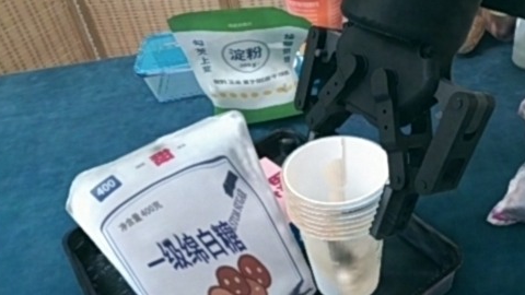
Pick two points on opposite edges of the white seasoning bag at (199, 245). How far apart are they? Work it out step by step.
Real span ≈ 12.4 cm
Edges: (131, 286), (277, 200)
Span in pixels = sqrt((277 - 131)^2 + (286 - 200)^2) = 169 px
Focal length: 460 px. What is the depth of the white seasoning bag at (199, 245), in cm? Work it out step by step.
Distance from the camera = focal length * real span / span in pixels = 460 * 12.4 / 169 = 33.8 cm
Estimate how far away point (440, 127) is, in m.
0.237
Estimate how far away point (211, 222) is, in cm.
33.5
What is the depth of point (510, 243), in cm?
44.5
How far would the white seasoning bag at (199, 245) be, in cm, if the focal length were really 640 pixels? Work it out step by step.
Distance from the camera = focal length * real span / span in pixels = 640 * 12.4 / 169 = 47.0 cm
